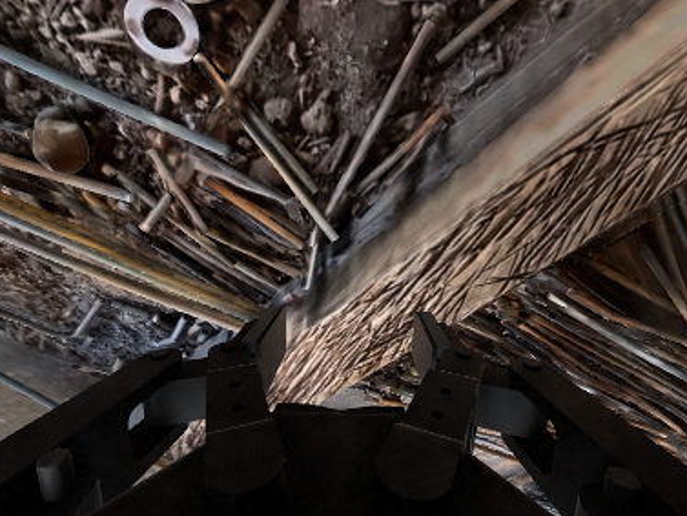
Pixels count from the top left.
How do the thin rod at 405,144 and the point at 520,214 compare, which is closer to the camera?
Answer:
the point at 520,214
How do the point at 73,123 and the point at 562,318 compare, which is closer to the camera?
Answer:
the point at 73,123
How do the point at 13,423 and the point at 664,219 compare, which is closer to the camera?
Answer:
the point at 664,219
